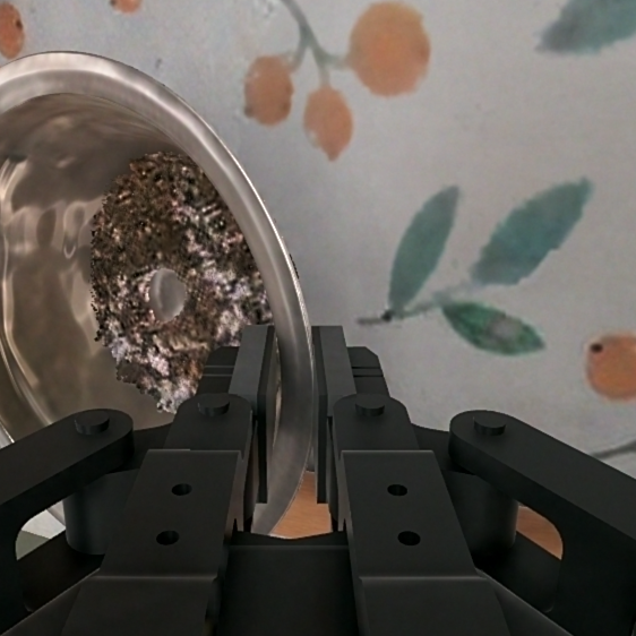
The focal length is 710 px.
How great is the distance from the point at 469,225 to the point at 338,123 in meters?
0.057

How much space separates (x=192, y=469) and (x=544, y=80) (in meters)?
0.167

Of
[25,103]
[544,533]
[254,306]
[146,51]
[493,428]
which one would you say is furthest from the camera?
[146,51]

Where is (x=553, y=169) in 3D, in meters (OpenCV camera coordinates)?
(0.070, -0.044, 0.212)

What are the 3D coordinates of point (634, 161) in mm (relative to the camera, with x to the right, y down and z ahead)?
(89, -44, 200)

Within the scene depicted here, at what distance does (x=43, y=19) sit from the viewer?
29.9 centimetres

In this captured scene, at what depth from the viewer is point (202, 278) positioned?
20.8 centimetres

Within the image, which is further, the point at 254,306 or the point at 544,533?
the point at 544,533

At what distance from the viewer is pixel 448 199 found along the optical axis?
23.1 centimetres

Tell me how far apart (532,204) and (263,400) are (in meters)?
0.131

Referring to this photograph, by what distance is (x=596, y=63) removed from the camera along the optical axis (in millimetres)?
198

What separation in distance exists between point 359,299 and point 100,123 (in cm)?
11.5

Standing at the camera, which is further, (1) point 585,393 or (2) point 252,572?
(1) point 585,393

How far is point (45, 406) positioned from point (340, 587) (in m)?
0.167

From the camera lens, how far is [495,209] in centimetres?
22.4

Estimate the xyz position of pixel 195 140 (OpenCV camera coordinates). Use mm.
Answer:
(-25, -36, 145)

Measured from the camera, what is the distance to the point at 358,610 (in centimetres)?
7.2

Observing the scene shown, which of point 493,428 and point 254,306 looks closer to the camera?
point 493,428

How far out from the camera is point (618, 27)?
7.59 inches

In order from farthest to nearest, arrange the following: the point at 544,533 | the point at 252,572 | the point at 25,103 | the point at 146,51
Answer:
the point at 146,51
the point at 544,533
the point at 25,103
the point at 252,572

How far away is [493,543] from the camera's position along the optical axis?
0.111 m

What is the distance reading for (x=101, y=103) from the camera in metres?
0.162

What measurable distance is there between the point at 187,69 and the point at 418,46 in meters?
0.094
